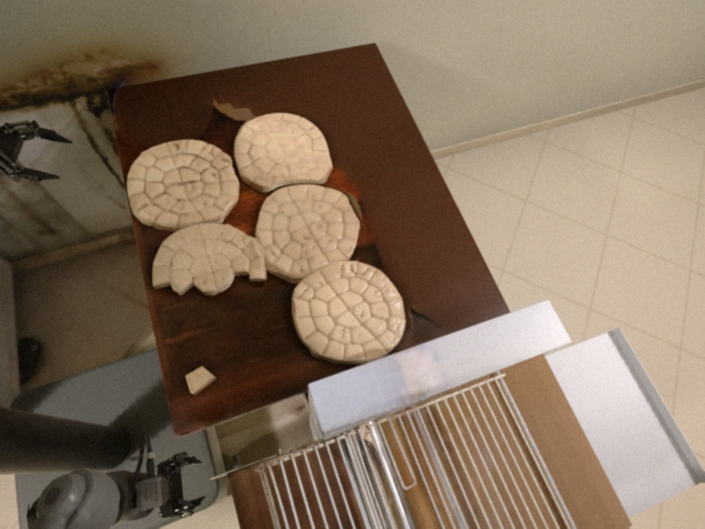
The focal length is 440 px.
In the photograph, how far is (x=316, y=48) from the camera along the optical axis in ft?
4.760

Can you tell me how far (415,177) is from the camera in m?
1.260

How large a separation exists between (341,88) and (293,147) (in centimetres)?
28.7

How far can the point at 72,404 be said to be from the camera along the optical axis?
1.492 meters

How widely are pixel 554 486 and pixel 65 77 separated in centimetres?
152.3

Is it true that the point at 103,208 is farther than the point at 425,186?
Yes

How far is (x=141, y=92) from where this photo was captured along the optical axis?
1.293m

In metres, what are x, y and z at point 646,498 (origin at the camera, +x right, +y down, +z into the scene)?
(0.590, 0.469, 0.888)

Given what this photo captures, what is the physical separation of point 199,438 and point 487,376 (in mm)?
1088

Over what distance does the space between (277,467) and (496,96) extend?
1.908 metres

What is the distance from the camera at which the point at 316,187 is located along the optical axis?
1188 millimetres

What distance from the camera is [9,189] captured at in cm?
151.3

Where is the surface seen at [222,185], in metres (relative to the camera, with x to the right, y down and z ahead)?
(-0.342, -0.209, 1.166)

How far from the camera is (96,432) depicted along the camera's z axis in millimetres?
1244

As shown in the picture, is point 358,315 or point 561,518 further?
point 358,315

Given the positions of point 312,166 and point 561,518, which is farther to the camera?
point 312,166

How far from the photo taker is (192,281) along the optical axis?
1.053 m
